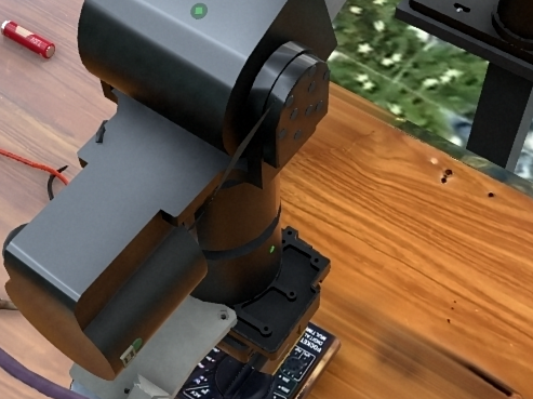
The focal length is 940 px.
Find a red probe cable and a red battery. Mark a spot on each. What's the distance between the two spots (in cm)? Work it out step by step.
Red probe cable: pixel (17, 158), depth ≈ 73.1 cm
Red battery: pixel (34, 45), depth ≈ 78.5 cm
Gap in the image plane ≈ 10.0 cm
Depth gap = 78.5 - 73.1 = 5.4 cm
Total distance = √(gap in the image plane² + depth gap²) = √(10.0² + 5.4²) = 11.4 cm
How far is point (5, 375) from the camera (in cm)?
64.5
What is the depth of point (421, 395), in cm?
63.2
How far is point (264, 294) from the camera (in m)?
0.468
